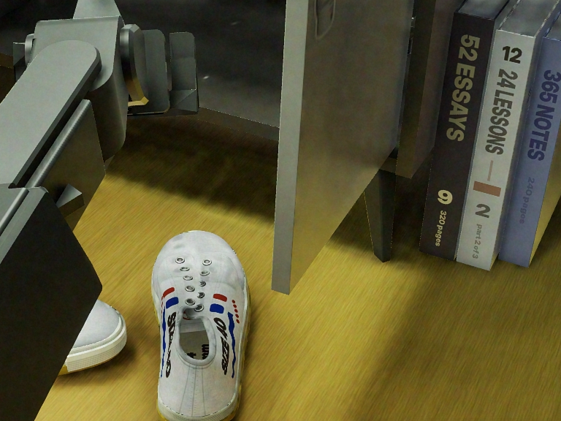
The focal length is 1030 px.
- How far are the point at (148, 41) and the white canvas sneaker located at (208, 312) from each other, in cm? Just the number.
= 24.9
- Given the white canvas sneaker located at (208, 312) and the point at (25, 29), return the one farther from the camera.
= point at (25, 29)
- Where along the depth axis is the point at (139, 7), counting from the camera, in cm? Just the number.
= 126.8
